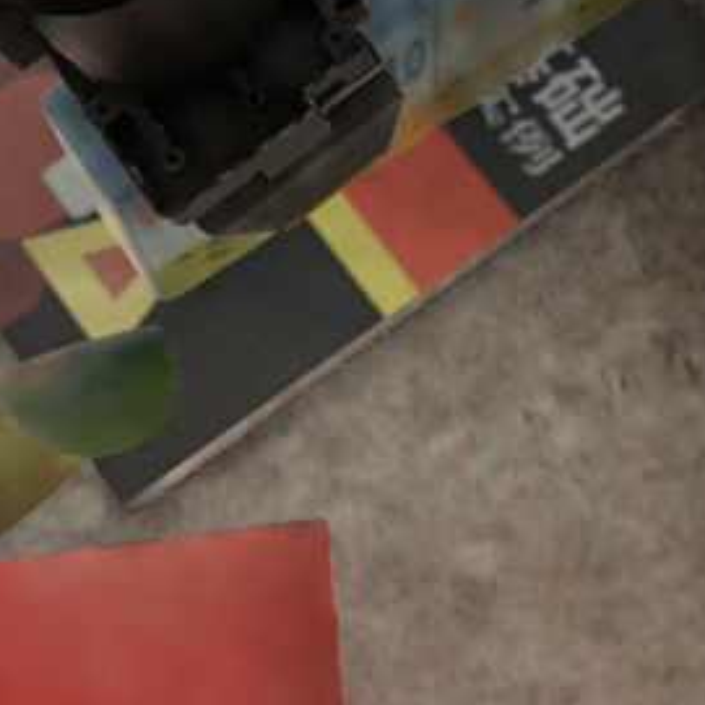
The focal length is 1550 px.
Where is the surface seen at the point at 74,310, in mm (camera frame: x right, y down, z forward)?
(-90, -14, 518)

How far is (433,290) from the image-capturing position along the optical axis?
20.90 inches

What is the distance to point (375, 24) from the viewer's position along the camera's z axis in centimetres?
41.0

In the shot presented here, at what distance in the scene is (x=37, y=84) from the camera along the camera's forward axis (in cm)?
53.9

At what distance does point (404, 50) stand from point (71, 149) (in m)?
0.094

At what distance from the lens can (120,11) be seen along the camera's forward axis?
1.015 ft

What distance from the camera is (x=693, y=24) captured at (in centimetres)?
54.5

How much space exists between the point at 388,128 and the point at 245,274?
0.135 metres

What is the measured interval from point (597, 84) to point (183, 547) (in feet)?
0.946

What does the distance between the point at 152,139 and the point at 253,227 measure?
5.5 cm

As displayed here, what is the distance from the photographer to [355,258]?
52.3 centimetres

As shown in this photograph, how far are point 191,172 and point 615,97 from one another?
232mm

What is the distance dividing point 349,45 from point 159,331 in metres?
0.086

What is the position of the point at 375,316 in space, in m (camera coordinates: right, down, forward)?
(0.008, -0.012, 0.517)

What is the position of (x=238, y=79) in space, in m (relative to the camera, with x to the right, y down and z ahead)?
(-0.026, -0.061, 0.348)

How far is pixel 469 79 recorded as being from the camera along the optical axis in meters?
0.475

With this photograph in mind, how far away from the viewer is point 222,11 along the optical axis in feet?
1.086

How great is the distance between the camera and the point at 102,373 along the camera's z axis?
26.5cm
